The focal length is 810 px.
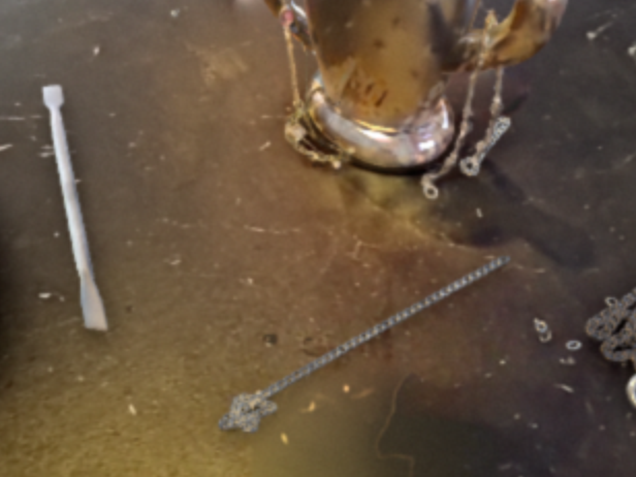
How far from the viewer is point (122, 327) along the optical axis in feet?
0.900

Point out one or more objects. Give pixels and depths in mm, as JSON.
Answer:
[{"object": "thin silver chain", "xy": [242, 424], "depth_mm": 253}, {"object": "gold necklace", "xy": [285, 21], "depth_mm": 285}, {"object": "bunched chain", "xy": [601, 316], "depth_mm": 268}]

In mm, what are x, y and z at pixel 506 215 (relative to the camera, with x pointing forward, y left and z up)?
(298, -65, 8)

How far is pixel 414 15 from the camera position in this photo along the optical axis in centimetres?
24.9

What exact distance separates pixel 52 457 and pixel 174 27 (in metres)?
0.198

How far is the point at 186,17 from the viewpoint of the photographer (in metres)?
0.362

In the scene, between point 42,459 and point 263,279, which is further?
point 263,279

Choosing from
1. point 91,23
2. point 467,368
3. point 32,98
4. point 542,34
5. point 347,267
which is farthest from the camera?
point 91,23

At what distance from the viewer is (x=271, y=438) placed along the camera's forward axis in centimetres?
25.2

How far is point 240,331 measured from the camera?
273mm

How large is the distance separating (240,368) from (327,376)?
2.8 cm

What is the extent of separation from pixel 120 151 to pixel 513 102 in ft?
0.507

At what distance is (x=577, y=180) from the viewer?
305 millimetres

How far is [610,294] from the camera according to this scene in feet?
0.917

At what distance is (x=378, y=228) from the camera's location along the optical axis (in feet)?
0.970

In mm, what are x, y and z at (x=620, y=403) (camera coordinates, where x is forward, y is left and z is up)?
(259, -89, -50)

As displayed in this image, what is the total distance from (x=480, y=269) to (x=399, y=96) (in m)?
0.064

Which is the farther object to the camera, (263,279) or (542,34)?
(263,279)
